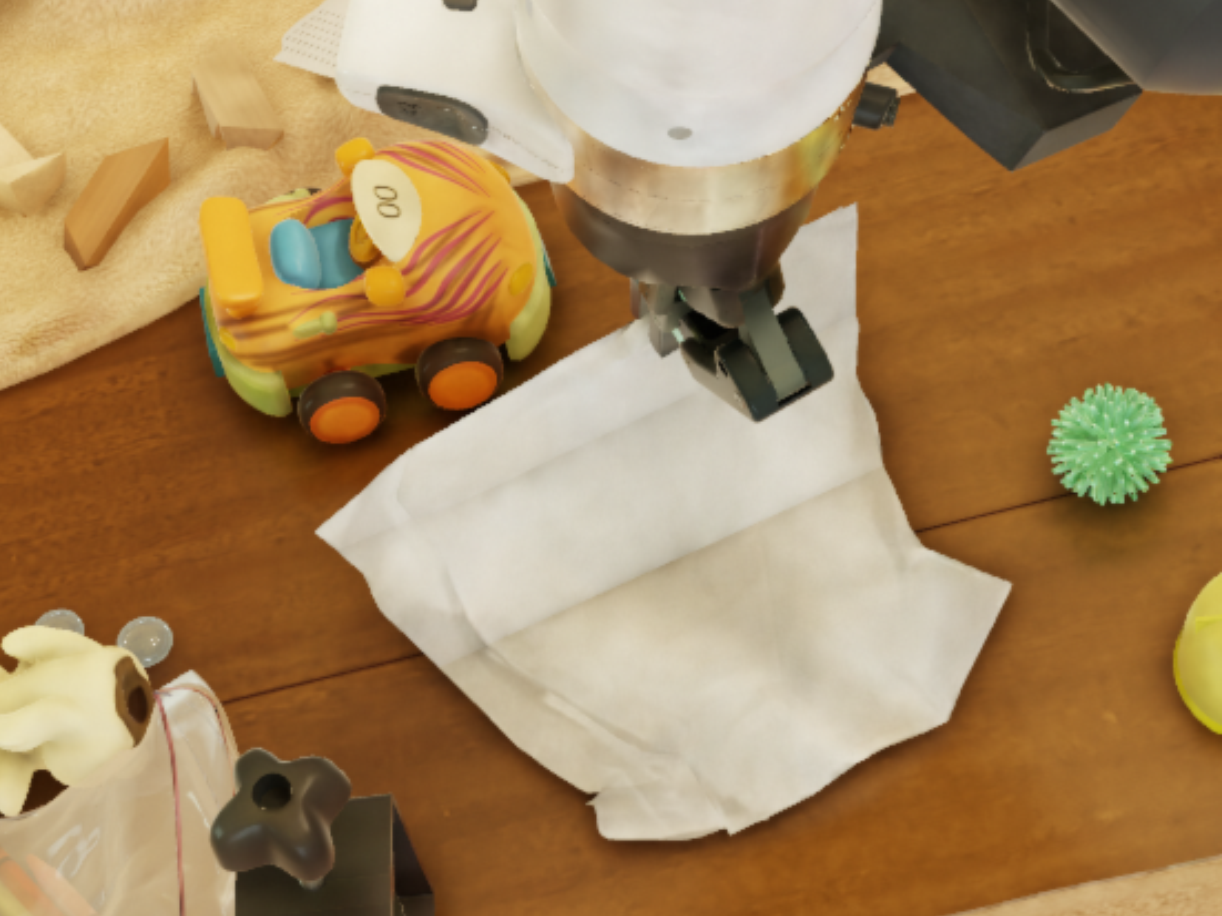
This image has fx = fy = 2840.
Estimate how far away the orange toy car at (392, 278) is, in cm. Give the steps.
Physical size ≈ 12.3 cm
Endpoints: (206, 330), (541, 237)
Apparent size = √((541 - 206)² + (330 - 237)²) = 348 px
Distance from the camera = focal length × physical size / apparent size = 2840 × 12.3 / 348 = 100.4 cm
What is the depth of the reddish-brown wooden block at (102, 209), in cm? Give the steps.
Physical size ≈ 5.8 cm
Endpoints: (66, 252), (165, 137)
Apparent size = √((165 - 66)² + (252 - 137)²) = 152 px
Distance from the camera = focal length × physical size / apparent size = 2840 × 5.8 / 152 = 108.4 cm
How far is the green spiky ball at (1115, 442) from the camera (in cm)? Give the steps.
Physical size ≈ 3.7 cm
Endpoints: (1053, 461), (1166, 428)
Apparent size = √((1166 - 1053)² + (461 - 428)²) = 118 px
Distance from the camera = focal length × physical size / apparent size = 2840 × 3.7 / 118 = 89.1 cm
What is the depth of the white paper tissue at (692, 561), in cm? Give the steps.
Physical size ≈ 16.0 cm
Endpoints: (576, 351), (818, 789)
Apparent size = √((818 - 576)² + (789 - 351)²) = 500 px
Distance from the camera = focal length × physical size / apparent size = 2840 × 16.0 / 500 = 90.9 cm
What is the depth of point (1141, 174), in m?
1.013
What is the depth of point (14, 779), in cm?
91.9
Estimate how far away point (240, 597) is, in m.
0.982
